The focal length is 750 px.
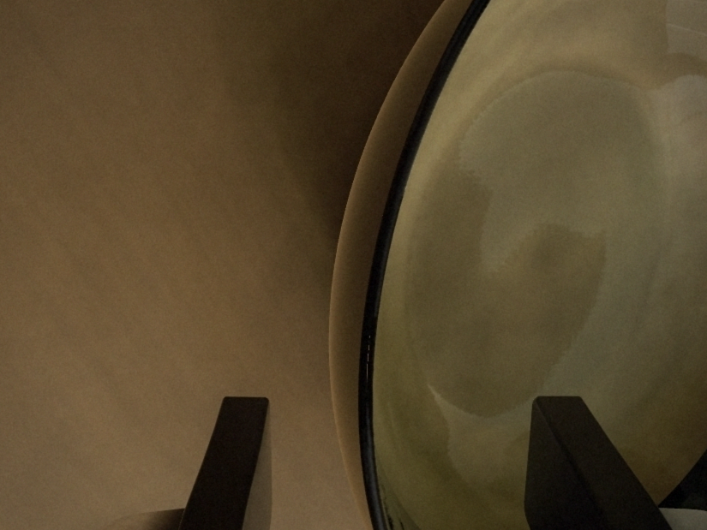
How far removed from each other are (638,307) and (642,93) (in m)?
0.07

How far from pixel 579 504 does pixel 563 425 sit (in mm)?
14

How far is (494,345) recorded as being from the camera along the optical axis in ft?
0.69

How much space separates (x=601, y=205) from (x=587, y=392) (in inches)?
2.32

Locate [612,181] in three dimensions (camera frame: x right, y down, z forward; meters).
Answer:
(0.076, -0.024, 0.224)

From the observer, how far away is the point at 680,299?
24.6cm

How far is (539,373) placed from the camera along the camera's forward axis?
0.739ft

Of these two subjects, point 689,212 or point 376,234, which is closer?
point 376,234

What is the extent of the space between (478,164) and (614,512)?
11.7 centimetres

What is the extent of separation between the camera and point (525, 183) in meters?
0.20

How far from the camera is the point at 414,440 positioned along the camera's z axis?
187 millimetres

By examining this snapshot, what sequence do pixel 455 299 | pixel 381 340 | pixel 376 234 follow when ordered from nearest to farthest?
pixel 376 234
pixel 381 340
pixel 455 299

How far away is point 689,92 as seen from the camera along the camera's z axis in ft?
0.72

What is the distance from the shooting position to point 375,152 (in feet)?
0.41

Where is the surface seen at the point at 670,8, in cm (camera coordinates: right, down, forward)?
(8.3, -6.7, 20.0)

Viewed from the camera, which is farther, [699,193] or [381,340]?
[699,193]

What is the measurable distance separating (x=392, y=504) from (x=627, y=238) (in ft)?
0.41

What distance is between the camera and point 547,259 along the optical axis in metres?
0.22

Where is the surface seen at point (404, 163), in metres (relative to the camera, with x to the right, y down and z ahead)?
(0.008, -0.015, 0.111)

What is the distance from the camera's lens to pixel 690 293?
0.808 ft

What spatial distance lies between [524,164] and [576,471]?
0.12m

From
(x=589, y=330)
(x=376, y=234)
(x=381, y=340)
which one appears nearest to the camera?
(x=376, y=234)
